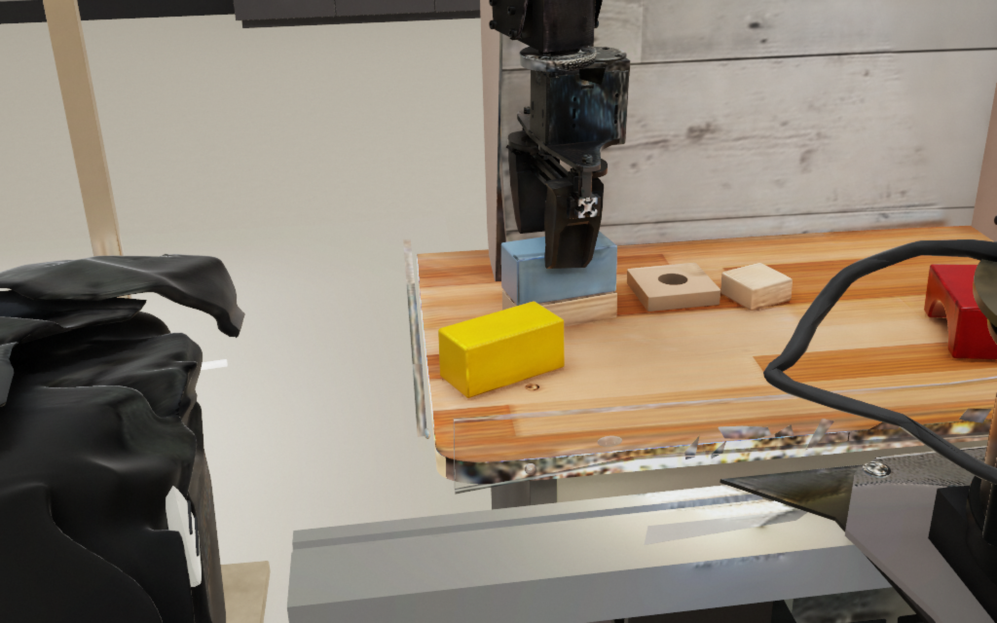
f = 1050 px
A gripper closing on the yellow block at (x=481, y=365) needs an opening of about 38mm.
In the real world, the longest dimension of the yellow block at (x=481, y=365) is about 66mm.
In camera coordinates, the wooden block at (x=673, y=294) has a depth of 610mm.
The distance between the lens and the plain wooden block at (x=609, y=304) is 600mm.
